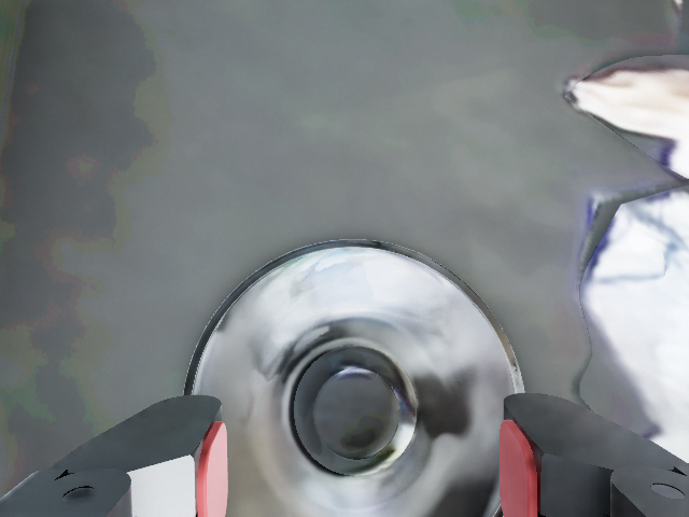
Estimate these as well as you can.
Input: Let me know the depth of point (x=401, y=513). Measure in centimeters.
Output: 21 centimeters
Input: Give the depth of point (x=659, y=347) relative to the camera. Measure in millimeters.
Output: 246 millimeters
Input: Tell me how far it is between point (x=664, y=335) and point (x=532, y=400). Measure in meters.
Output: 0.16 meters
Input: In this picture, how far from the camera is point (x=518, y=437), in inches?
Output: 5 inches
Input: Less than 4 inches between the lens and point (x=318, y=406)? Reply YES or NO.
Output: NO
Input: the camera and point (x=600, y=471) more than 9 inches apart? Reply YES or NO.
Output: NO
